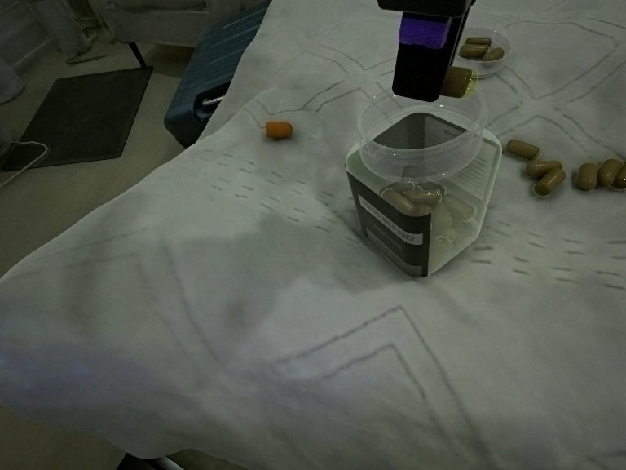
By my estimate, the capsule at (x=454, y=79) is 13.0 cm from the camera.
Seen from the camera, the point at (x=66, y=386) lies at a depth of 18.7 cm.
The segment joining the point at (x=261, y=250) and the clear jar at (x=421, y=153) has a length of 12.9 cm.
Going straight from the point at (x=92, y=364) to the point at (x=452, y=361) covers 21.7 cm.
From the camera's viewpoint, the farther of the point at (x=465, y=403) and the clear jar at (x=421, y=153) is the point at (x=465, y=403).
The point at (x=261, y=250) lies at roughly 21.7 cm from the camera.
The range from the camera to the point at (x=452, y=361) is 17.3 cm.
From the lens, the point at (x=92, y=364) is about 18.2 cm away.
